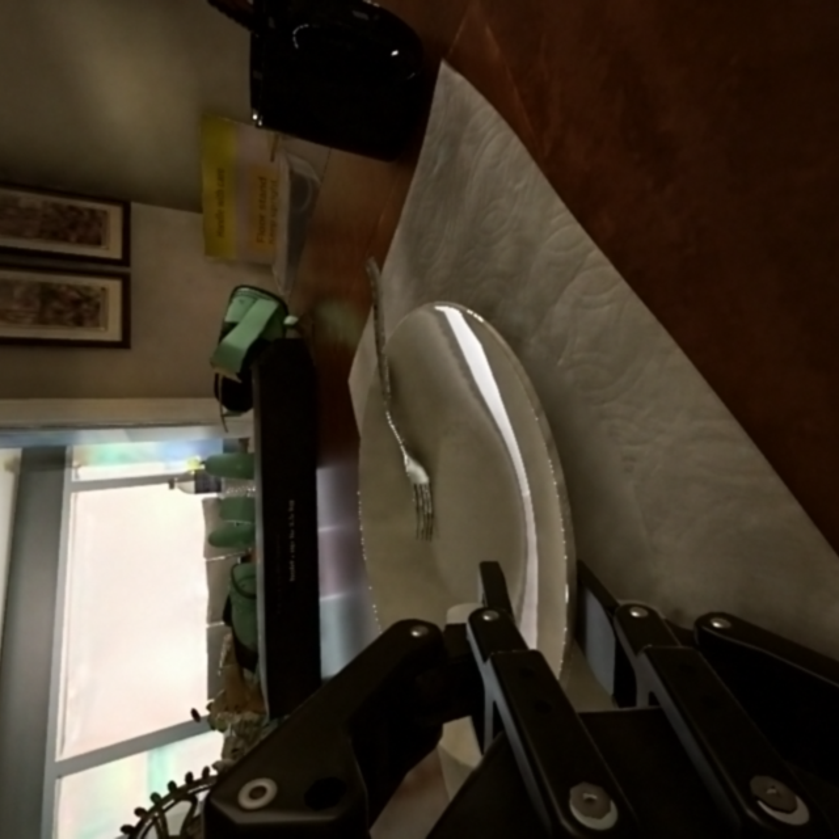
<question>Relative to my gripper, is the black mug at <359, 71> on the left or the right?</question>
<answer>left</answer>
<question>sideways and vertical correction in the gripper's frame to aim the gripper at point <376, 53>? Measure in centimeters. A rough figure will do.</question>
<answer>left: 7 cm, up: 27 cm</answer>
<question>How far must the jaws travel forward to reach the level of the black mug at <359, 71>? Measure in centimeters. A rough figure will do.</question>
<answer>14 cm</answer>
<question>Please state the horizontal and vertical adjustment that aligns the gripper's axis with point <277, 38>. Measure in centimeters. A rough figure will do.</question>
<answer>left: 12 cm, up: 26 cm</answer>
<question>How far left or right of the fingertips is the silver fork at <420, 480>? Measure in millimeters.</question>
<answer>left: 43 mm</answer>
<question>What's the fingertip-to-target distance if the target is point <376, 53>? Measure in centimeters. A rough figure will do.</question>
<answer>31 cm</answer>
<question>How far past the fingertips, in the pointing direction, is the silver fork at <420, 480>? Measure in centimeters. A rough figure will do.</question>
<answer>13 cm</answer>
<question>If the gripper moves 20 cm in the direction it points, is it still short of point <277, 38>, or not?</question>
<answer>no</answer>
